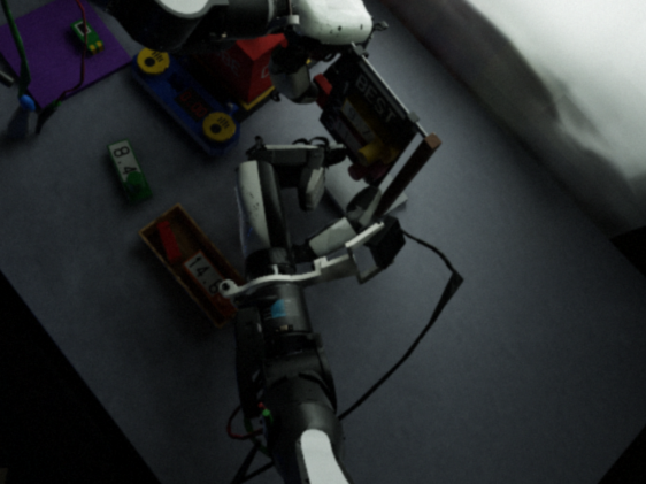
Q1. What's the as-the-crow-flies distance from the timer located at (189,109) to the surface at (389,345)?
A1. Measured point to point, the timer located at (189,109) and the surface at (389,345) are 361 mm apart.

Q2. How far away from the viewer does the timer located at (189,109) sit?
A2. Seen from the camera, the timer located at (189,109) lies at a depth of 770 mm.

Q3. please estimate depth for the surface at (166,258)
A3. Relative to the camera, the surface at (166,258) sits at a depth of 730 mm.

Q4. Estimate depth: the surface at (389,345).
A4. The surface at (389,345) is at a depth of 750 mm.

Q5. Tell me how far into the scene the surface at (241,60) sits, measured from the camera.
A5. From where the picture was taken, the surface at (241,60) is about 733 mm away.

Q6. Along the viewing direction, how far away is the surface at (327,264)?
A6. By my estimate, the surface at (327,264) is 589 mm from the camera.

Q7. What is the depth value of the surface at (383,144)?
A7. The surface at (383,144) has a depth from the camera of 652 mm.

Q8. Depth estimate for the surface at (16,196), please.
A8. The surface at (16,196) is at a depth of 724 mm.

